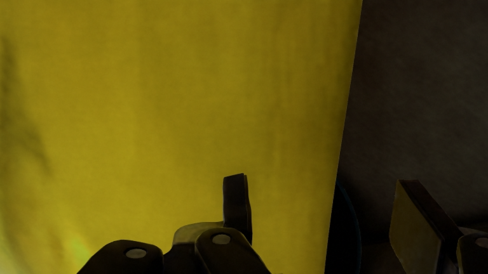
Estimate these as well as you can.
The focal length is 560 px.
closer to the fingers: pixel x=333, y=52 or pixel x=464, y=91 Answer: Pixel x=333, y=52.
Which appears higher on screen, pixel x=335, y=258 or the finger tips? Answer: The finger tips.
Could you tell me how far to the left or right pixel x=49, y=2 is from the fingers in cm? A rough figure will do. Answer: 9 cm to the left.
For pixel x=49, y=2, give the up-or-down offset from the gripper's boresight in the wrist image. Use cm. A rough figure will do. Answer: 6 cm up.
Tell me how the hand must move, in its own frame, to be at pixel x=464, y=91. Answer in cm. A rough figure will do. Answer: 8 cm to the right, then 1 cm up, then 9 cm forward.
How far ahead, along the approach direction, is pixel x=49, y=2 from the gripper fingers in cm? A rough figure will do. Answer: 3 cm.
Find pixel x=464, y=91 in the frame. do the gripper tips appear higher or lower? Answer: Lower.
